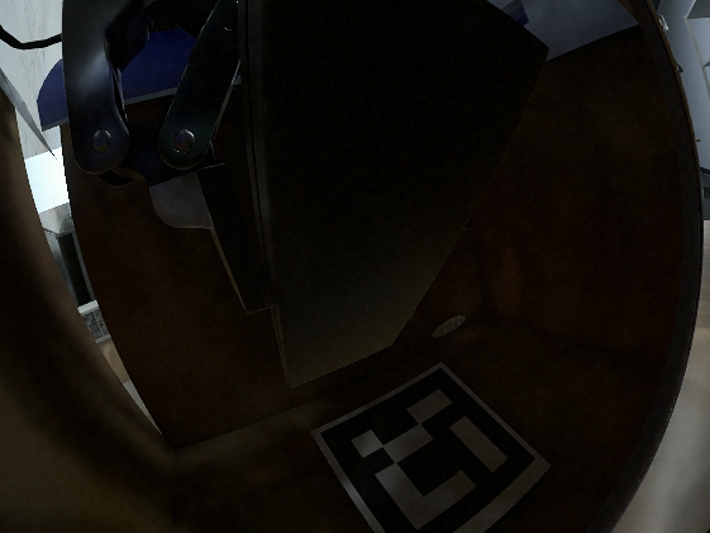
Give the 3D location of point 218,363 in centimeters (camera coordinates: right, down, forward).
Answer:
(-7.3, 5.3, 15.4)

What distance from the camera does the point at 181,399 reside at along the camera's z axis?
0.146 meters

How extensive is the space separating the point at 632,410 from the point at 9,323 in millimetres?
242

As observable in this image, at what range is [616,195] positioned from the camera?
11.3 cm

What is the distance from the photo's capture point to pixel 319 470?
12.5 cm

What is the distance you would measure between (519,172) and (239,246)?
6.50 inches

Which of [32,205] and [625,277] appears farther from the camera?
[625,277]

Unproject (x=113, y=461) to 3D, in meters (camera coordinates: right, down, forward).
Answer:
(-0.094, 0.079, 0.082)

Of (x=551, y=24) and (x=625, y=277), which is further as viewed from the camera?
(x=625, y=277)

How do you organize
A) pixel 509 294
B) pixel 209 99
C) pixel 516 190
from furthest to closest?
1. pixel 509 294
2. pixel 516 190
3. pixel 209 99

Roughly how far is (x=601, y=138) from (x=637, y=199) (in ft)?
0.109

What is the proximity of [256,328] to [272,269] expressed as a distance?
109 mm

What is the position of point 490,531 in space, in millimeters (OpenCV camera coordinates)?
(47, 91, 75)

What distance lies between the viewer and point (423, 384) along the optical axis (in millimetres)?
127

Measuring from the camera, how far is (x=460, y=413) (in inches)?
4.48

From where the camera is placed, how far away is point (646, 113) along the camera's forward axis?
0.083 meters

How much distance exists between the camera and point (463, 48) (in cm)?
4.1

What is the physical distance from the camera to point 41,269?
0.290 feet

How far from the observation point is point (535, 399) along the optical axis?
0.428 ft

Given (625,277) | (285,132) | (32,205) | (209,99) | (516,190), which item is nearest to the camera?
(285,132)

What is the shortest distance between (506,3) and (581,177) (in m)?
0.103

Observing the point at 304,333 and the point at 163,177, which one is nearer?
the point at 163,177

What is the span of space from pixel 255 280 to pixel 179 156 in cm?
3.4
